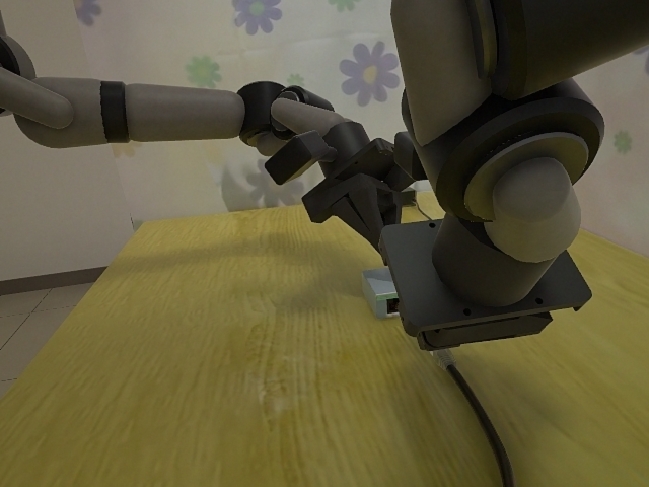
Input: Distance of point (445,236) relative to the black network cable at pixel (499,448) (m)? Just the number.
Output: 0.122
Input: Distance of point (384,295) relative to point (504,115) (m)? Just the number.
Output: 0.274
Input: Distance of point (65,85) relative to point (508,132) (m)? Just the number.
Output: 0.457
